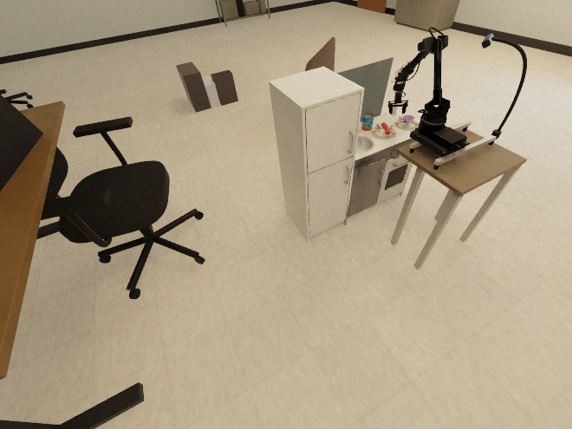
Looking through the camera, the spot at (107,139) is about 1.41m away.
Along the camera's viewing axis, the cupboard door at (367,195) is 1.56m out.
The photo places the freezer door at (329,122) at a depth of 1.06m.
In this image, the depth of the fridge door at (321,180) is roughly 1.27m.
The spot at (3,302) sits 0.67m from the camera.
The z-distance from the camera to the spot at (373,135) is 1.44m.
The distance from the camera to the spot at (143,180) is 1.37m.
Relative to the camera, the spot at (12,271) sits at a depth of 0.73m.
